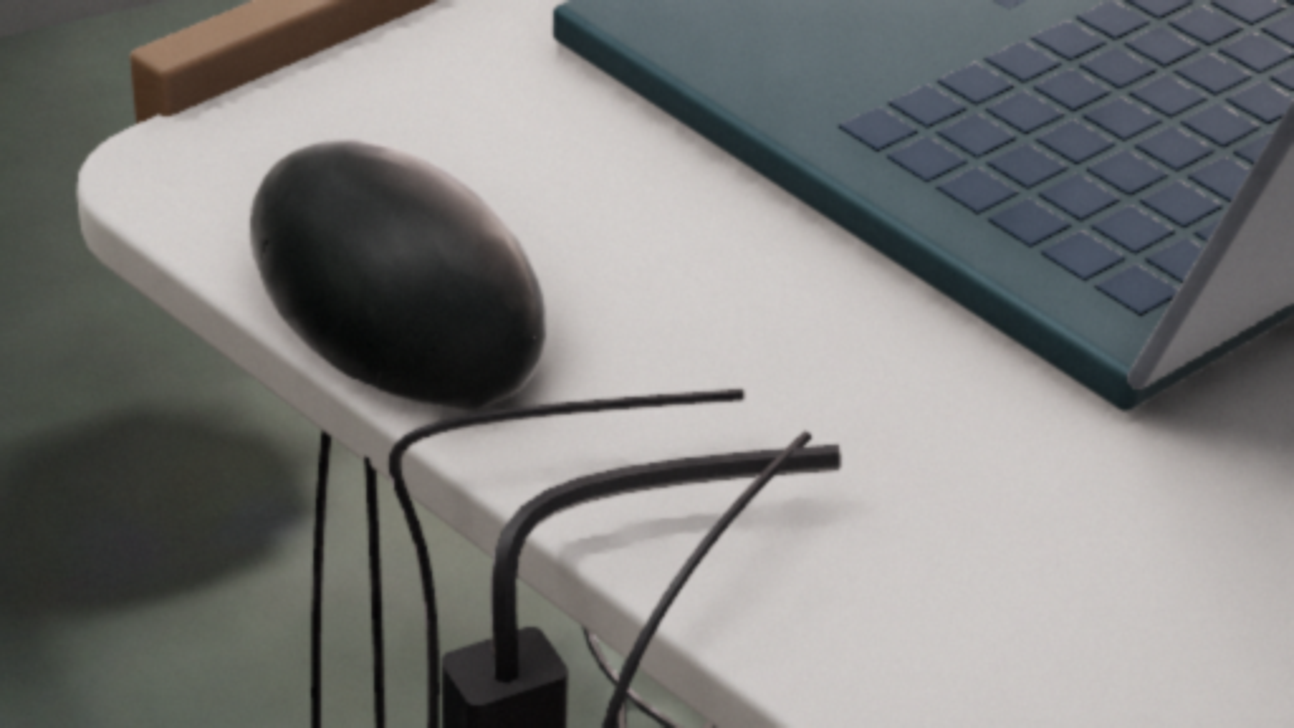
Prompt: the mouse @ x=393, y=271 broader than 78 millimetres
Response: no

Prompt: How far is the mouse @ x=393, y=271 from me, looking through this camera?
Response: 642 millimetres

